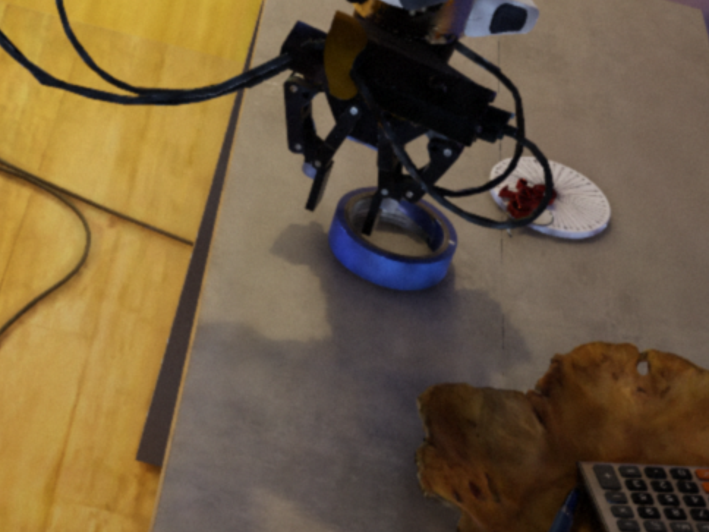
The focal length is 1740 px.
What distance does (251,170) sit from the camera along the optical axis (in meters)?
1.37

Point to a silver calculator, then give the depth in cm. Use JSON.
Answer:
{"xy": [648, 515], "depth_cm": 111.4}

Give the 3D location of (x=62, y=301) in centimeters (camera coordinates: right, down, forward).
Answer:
(-39.9, 4.8, 236.5)

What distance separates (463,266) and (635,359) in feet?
0.58

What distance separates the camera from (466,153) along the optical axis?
1.48 meters

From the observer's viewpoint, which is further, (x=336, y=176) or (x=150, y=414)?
(x=150, y=414)

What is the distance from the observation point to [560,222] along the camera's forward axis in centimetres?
141.7

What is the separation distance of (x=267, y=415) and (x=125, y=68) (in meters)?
1.81

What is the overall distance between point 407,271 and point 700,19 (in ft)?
2.18

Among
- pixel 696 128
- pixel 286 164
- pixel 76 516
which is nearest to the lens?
pixel 286 164

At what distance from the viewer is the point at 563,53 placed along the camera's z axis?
1.67m

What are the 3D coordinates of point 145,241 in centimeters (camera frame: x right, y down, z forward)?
(-30.3, -3.6, 252.4)

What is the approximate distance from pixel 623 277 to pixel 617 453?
0.24m

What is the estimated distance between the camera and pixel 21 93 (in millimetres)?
2737

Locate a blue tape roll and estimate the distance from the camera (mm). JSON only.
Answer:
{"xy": [394, 274], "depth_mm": 1286}

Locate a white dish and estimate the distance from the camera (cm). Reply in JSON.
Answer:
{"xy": [592, 211], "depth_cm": 144.3}

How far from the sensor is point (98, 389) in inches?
88.47

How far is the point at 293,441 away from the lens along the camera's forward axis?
3.714ft

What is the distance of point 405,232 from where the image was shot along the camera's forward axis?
1358mm
